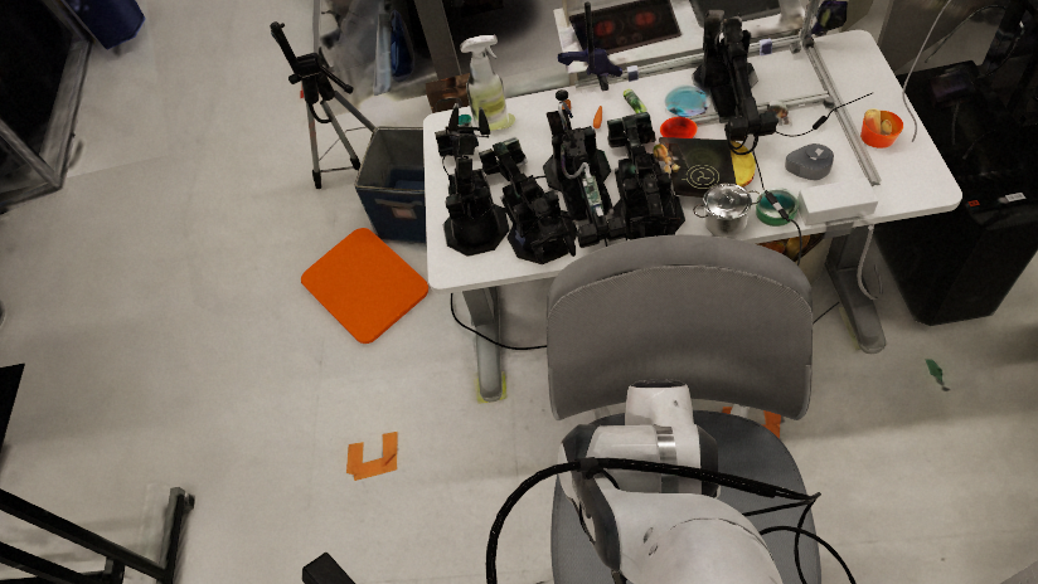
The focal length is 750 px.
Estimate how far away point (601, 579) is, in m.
1.40
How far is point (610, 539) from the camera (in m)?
0.69
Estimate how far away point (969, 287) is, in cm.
194.1
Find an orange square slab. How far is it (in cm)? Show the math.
Position in the image: (339, 277)
Opposite edges: (332, 315), (396, 253)
Span in the image = √((396 - 332)² + (315 - 253)²) = 89 px
Real span ≈ 31.3 cm
Depth = focal length × real span / span in the image = 750 × 31.3 / 89 = 263.8 cm
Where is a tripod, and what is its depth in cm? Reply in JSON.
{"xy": [311, 68], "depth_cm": 239.3}
